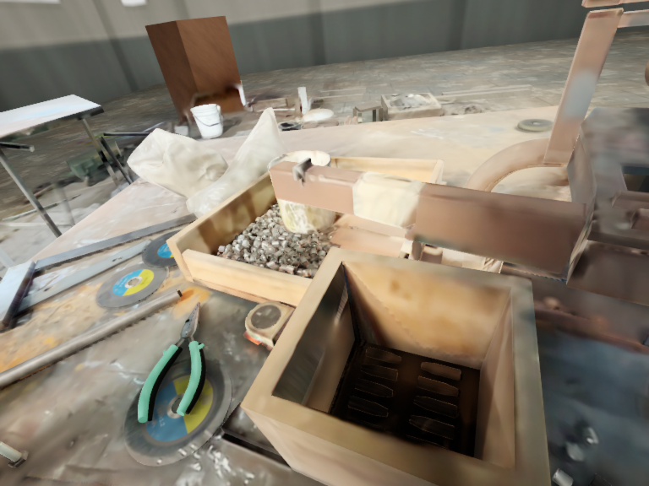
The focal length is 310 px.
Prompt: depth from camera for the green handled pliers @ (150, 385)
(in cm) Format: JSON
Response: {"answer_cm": 30.5}

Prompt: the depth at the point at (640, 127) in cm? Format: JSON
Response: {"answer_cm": 28.2}

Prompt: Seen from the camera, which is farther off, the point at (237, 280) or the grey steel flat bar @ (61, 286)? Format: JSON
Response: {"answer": "grey steel flat bar @ (61, 286)"}

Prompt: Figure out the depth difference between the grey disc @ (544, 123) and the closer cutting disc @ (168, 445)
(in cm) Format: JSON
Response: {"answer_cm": 52.8}

